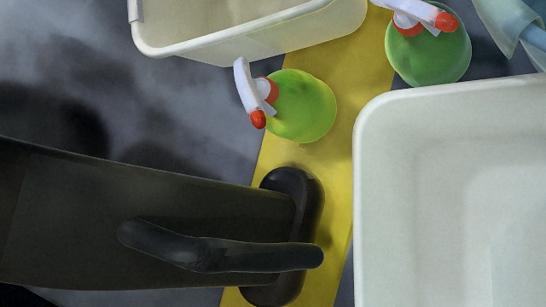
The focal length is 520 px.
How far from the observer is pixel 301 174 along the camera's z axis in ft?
2.051

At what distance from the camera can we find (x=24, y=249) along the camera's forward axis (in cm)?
40.0

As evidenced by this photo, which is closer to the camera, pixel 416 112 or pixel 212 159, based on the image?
pixel 416 112

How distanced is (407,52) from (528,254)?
0.242 m

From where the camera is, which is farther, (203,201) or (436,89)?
(203,201)

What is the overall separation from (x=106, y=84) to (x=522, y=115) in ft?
2.060

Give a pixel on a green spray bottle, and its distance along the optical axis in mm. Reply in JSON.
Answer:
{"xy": [317, 112], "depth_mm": 594}

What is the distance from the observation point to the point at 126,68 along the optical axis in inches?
32.80

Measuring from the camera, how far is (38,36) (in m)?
0.945

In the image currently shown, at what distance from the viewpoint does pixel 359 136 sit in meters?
0.479

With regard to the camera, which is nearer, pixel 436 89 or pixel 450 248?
pixel 436 89

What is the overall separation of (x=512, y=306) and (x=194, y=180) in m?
0.349

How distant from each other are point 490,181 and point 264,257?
0.267 metres

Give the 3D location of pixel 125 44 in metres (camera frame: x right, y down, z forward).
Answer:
(-0.238, -0.176, 0.841)

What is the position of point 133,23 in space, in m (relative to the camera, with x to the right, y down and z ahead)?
(-0.170, -0.159, 0.633)

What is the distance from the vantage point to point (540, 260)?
527 millimetres

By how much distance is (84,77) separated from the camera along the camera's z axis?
2.872 ft

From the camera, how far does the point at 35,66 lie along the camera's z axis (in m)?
0.939
